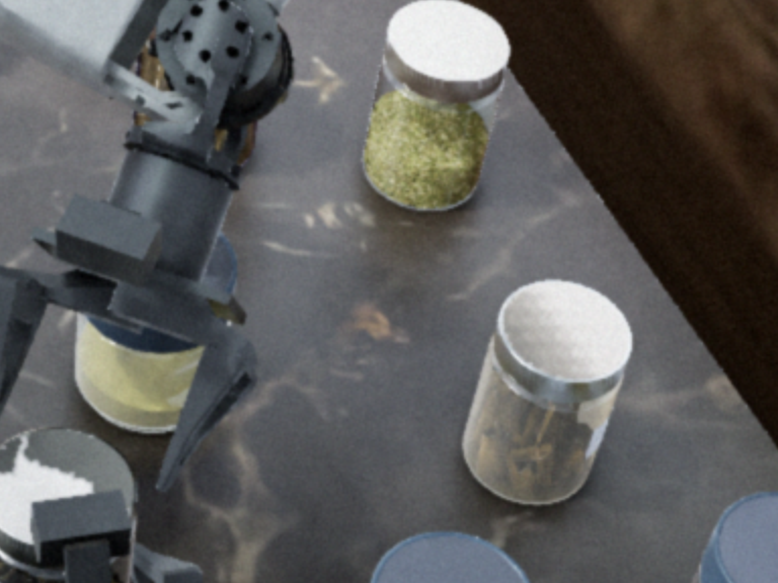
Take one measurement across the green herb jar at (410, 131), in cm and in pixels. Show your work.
Actual size: about 7.8 cm
Edges: (369, 121), (485, 150)
Apparent size = sqrt((485 - 369)^2 + (150 - 121)^2) = 120 px
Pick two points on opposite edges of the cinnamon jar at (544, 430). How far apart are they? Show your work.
Actual size: about 7.7 cm
Edges: (472, 408), (597, 447)
Apparent size = sqrt((597 - 472)^2 + (447 - 408)^2) = 131 px
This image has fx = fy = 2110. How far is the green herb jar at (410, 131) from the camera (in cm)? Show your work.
Depth = focal length * actual size / apparent size = 2110 * 7.8 / 120 = 137.2 cm
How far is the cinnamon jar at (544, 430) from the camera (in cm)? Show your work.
Depth = focal length * actual size / apparent size = 2110 * 7.7 / 131 = 124.0 cm
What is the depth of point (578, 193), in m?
1.43
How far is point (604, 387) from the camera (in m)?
1.19
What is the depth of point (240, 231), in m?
1.34
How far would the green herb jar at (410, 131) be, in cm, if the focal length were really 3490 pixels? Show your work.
Depth = focal length * actual size / apparent size = 3490 * 7.8 / 120 = 226.8 cm
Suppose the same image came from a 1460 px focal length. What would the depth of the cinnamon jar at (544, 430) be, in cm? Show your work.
Depth = focal length * actual size / apparent size = 1460 * 7.7 / 131 = 85.8 cm
